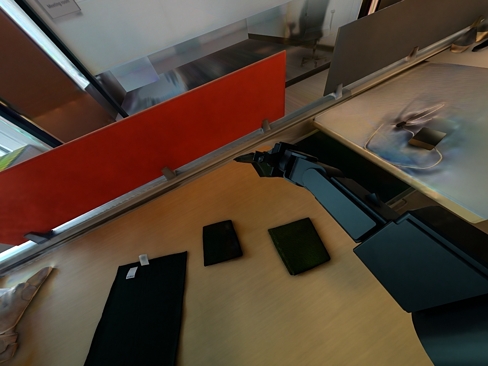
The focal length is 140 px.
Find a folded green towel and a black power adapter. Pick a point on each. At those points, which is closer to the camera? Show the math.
Folded green towel: at (291, 237), depth ~ 52.5 cm
Black power adapter: at (419, 139), depth ~ 62.6 cm
Comparison: 52.5 < 62.6
Answer: folded green towel
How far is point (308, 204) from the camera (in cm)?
59.8
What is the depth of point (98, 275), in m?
0.606
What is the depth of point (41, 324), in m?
0.541
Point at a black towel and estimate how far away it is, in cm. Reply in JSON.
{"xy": [138, 333], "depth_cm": 46.3}
